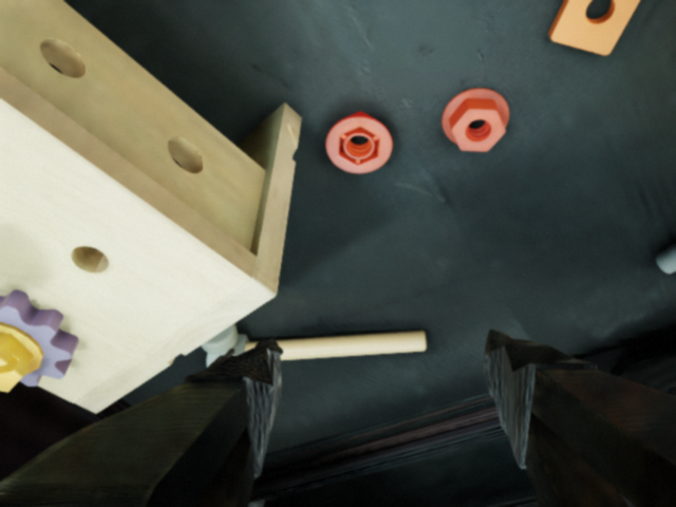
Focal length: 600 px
| distance between the red round nut at column 373, row 149 and the red toy fastener at column 470, row 100 | 5.4 cm. |
| the orange strip at column 594, row 39 / the purple gear at column 50, row 339 distance | 26.9 cm. |
| measured depth of the red round nut at column 373, row 149 | 31.5 cm. |
| farther from lens, the orange strip at column 594, row 39 or the point at column 485, row 420 | The point at column 485, row 420. |
| the purple gear at column 50, row 339 range from camera | 23.5 cm. |
| lens-to-red toy fastener at column 470, row 100 distance | 30.2 cm. |
